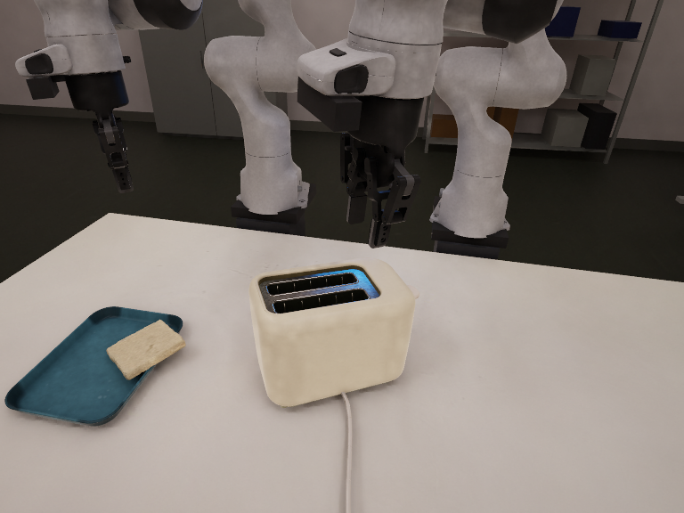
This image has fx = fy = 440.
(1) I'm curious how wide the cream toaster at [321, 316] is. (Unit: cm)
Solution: 21.5 cm
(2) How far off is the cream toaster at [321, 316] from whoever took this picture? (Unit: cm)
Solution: 56.0 cm
